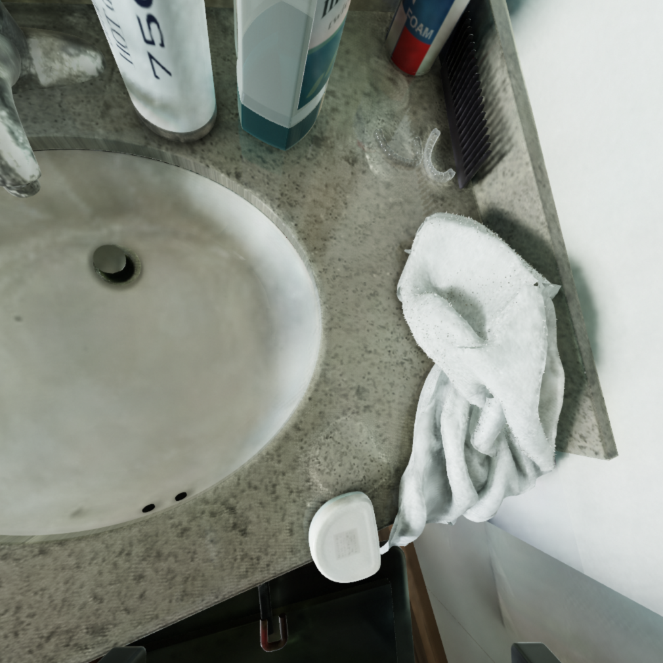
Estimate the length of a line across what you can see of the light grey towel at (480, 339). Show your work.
Real size ~ 32.9 cm
Edge pixels: (469, 519), (488, 228)
Size in pixels = sqrt((488 - 469)**2 + (519 - 228)**2) = 292 px
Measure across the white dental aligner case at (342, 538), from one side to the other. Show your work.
Real size ~ 6.7 cm
Edge pixels: (309, 544), (377, 532)
Size in pixels = sqrt((377 - 309)**2 + (544 - 532)**2) = 69 px
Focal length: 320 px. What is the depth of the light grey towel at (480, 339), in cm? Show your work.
Distance from the camera = focal length * real size / size in pixels = 320 * 32.9 / 292 = 36.1 cm
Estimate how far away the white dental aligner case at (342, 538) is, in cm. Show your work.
Distance from the camera = focal length * real size / size in pixels = 320 * 6.7 / 69 = 31.1 cm
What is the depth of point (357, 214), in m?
0.35
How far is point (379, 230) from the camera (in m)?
0.36
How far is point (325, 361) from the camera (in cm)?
33.8
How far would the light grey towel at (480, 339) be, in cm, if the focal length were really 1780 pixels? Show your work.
Distance from the camera = focal length * real size / size in pixels = 1780 * 32.9 / 292 = 200.6 cm
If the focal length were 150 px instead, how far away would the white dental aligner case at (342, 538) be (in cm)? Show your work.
Distance from the camera = focal length * real size / size in pixels = 150 * 6.7 / 69 = 14.6 cm
